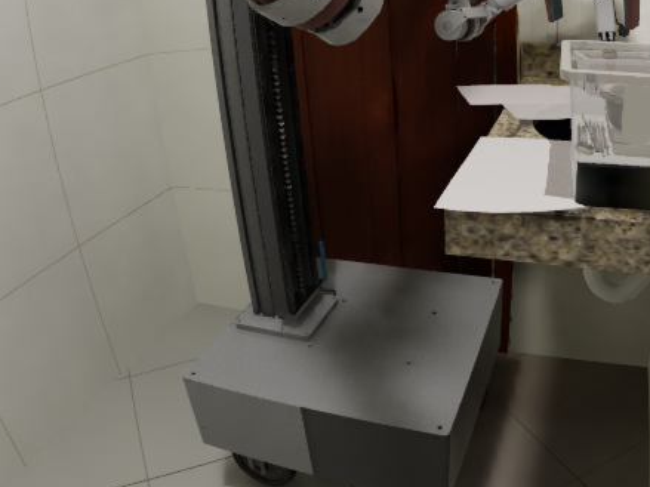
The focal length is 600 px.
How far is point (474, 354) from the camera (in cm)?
118.8
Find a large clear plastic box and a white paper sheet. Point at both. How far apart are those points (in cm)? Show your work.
Large clear plastic box: at (635, 111), depth ≈ 63.8 cm
White paper sheet: at (504, 92), depth ≈ 126.5 cm
Difference in the image plane ≈ 16.4 cm
Depth difference = 126.5 − 63.8 = 62.7 cm
Straight-line distance = √(difference in the image plane² + depth difference²) = √(16.4² + 62.7²) = 64.8 cm
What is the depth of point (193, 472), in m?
1.419
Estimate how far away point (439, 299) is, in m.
1.386
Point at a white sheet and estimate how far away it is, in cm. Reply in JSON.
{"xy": [484, 178], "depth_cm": 80.5}
